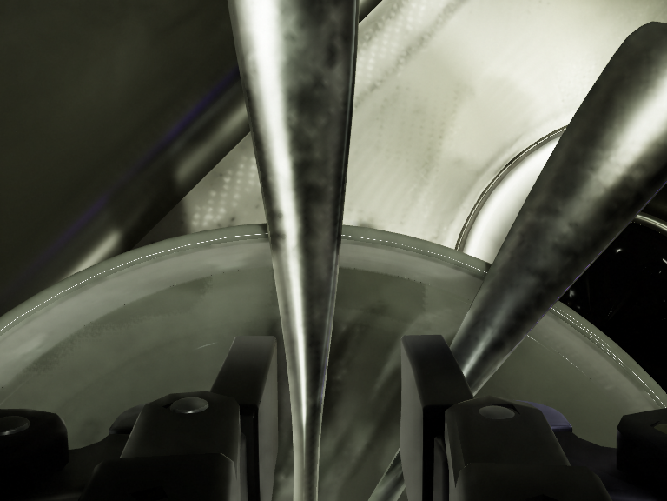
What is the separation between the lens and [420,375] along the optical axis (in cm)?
11.0

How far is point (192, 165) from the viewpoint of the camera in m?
0.195

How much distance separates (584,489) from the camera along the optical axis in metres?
0.061

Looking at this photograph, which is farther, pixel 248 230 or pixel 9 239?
pixel 9 239

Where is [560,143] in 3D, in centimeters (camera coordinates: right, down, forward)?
(3.8, -1.8, 12.8)

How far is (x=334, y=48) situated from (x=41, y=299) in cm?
6.3

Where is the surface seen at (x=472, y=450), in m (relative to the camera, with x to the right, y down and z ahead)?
(0.014, 0.020, 0.078)

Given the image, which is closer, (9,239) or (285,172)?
(285,172)

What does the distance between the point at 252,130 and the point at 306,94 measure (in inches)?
0.42

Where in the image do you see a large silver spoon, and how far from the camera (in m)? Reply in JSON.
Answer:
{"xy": [280, 36], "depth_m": 0.120}

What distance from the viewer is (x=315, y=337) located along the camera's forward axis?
13.5cm

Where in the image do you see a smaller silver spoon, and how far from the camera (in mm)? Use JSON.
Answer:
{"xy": [591, 183], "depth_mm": 127}

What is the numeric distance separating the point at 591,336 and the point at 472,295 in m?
0.023

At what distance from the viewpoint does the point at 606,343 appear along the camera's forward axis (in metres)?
0.133

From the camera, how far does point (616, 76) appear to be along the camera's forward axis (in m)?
0.124

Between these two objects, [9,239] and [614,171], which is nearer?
[614,171]

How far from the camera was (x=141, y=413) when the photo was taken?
8.7 cm

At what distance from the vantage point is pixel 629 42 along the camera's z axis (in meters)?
0.123
